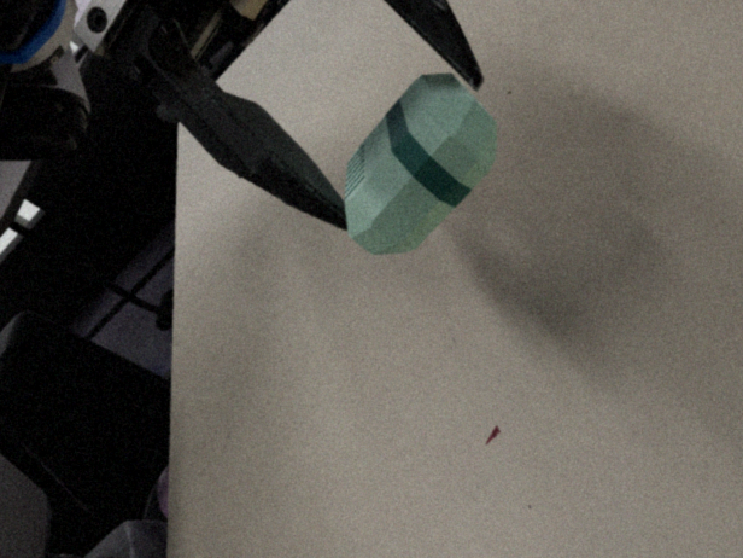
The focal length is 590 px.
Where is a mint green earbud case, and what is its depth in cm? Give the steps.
Location: (460, 137)
Opposite edges: (353, 240), (475, 97)
Size in the image = √((475 - 353)² + (240 - 97)²) = 188 px
Real size ≈ 4.5 cm
Depth = focal length × real size / size in the image = 590 × 4.5 / 188 = 14.1 cm
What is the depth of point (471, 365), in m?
0.220
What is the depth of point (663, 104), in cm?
22.6
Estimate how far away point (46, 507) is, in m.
0.337
